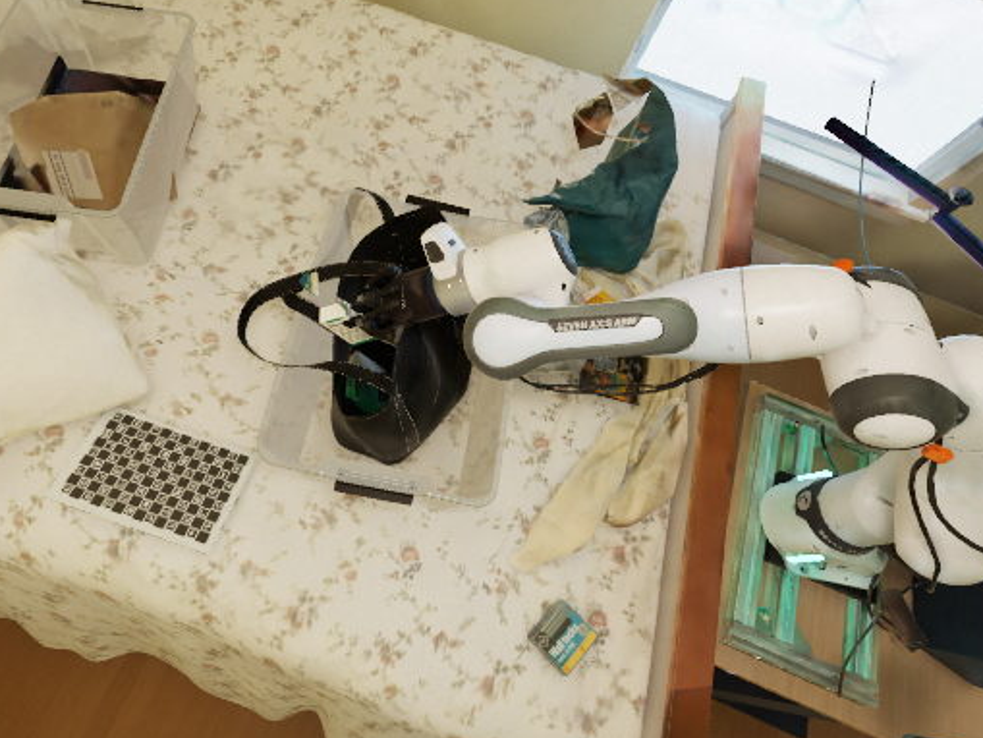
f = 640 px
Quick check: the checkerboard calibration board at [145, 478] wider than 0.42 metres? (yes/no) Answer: No
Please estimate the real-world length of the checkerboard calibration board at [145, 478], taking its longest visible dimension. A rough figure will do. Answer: About 0.3 metres
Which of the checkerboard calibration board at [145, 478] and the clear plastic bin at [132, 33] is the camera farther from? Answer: The clear plastic bin
